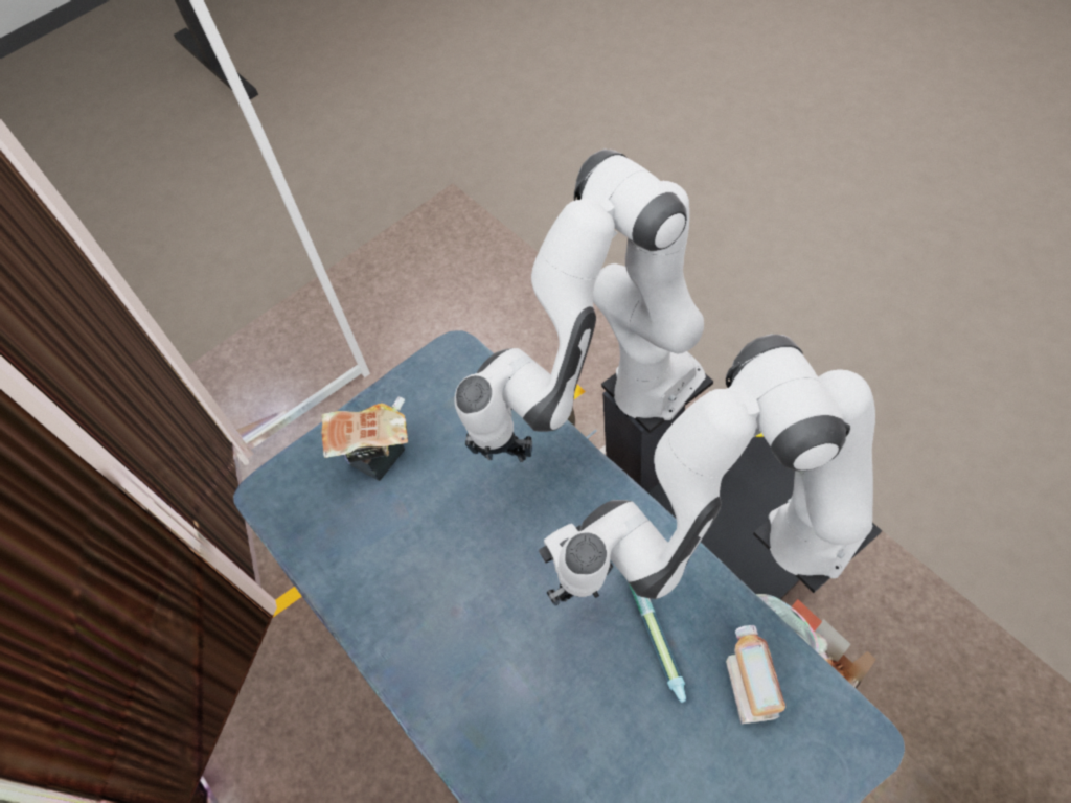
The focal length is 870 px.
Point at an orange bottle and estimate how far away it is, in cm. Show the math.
Location: (770, 697)
Endpoints: (747, 634), (769, 714)
Apparent size = √((769 − 747)² + (714 − 634)²) = 83 px
True size ≈ 14.7 cm
Distance from the camera = focal length × true size ÷ apparent size = 870 × 14.7 ÷ 83 = 154.1 cm
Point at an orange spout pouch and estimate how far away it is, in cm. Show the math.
Location: (386, 431)
Endpoints: (322, 436), (405, 421)
Apparent size = √((405 − 322)² + (436 − 421)²) = 84 px
True size ≈ 18.5 cm
Distance from the camera = focal length × true size ÷ apparent size = 870 × 18.5 ÷ 84 = 191.6 cm
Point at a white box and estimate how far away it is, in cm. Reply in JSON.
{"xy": [745, 708], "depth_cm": 162.9}
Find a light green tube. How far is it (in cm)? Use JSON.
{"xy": [646, 604], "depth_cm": 177.7}
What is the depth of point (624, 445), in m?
2.182
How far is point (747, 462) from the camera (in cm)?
258.8
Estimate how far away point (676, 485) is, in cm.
133.8
